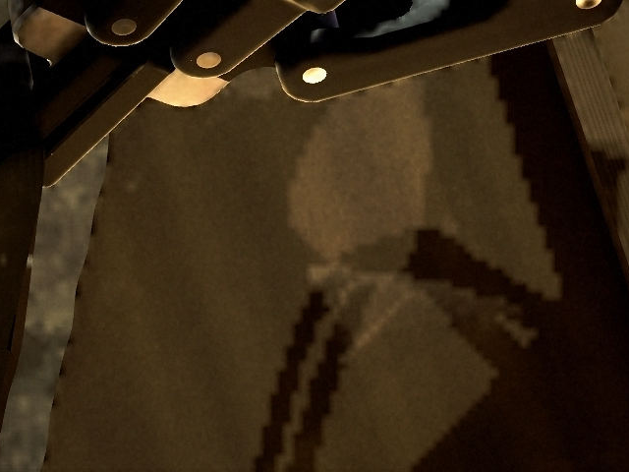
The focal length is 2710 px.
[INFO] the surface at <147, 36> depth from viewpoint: 43.9 cm
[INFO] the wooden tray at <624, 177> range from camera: 51.8 cm
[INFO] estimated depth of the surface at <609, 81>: 52.6 cm
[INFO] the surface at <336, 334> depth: 53.3 cm
